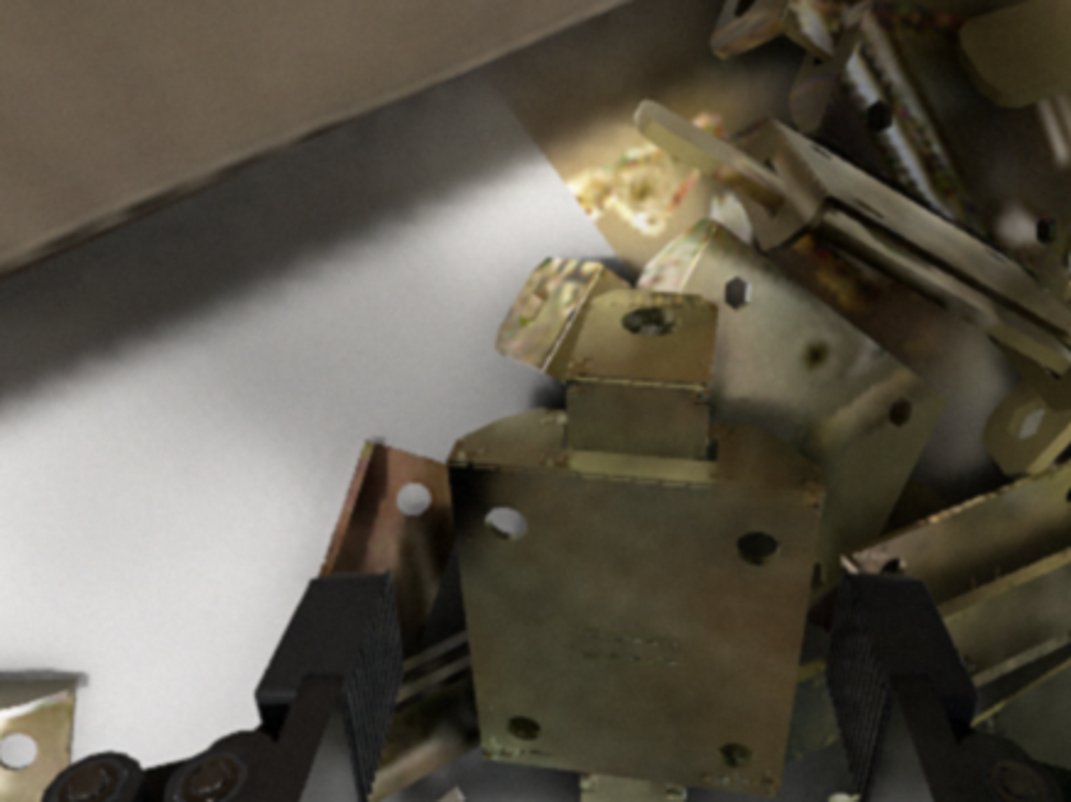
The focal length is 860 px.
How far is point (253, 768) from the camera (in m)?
0.075
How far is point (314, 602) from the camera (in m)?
0.093
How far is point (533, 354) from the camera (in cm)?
11.2
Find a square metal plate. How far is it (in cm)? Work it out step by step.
Location: (648, 535)
Opposite edges: (461, 586), (818, 541)
Span in pixels = sqrt((818 - 461)^2 + (586 - 541)^2) = 360 px
Actual span ≈ 4.2 cm
Distance from the camera = focal length * actual span / span in pixels = 860 * 4.2 / 360 = 10.0 cm
